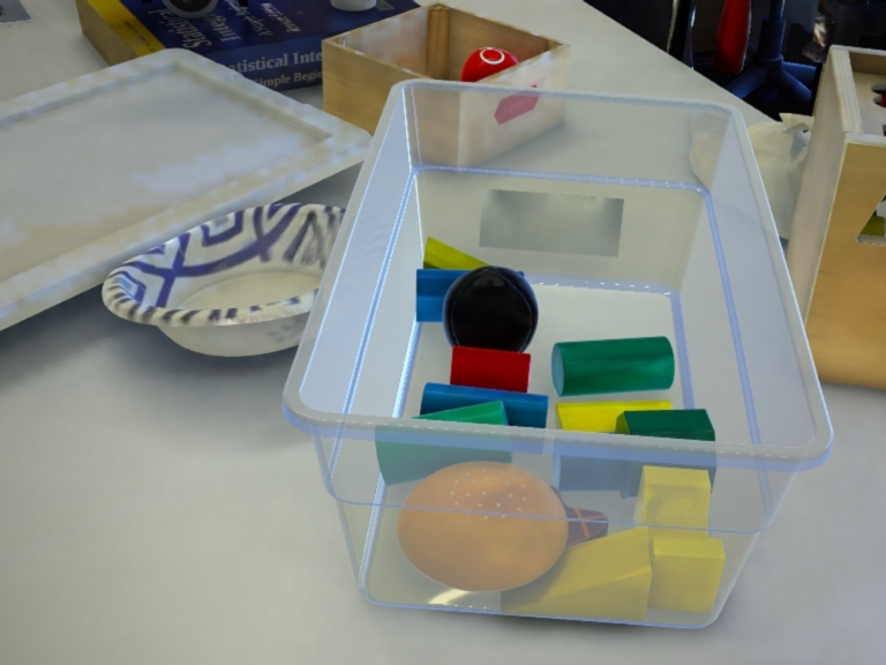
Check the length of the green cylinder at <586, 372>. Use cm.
6.4 cm, roughly.
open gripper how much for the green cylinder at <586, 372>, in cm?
It measures about 2.8 cm.
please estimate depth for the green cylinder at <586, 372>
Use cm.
61.9 cm or so.
